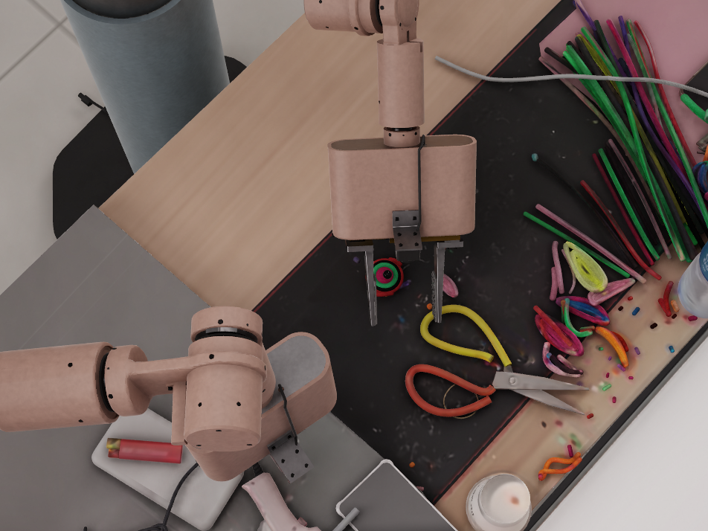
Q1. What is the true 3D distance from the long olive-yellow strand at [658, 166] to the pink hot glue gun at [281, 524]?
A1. approx. 58 cm

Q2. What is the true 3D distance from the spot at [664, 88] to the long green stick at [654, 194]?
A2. approx. 15 cm

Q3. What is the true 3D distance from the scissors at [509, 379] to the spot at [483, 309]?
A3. approx. 9 cm

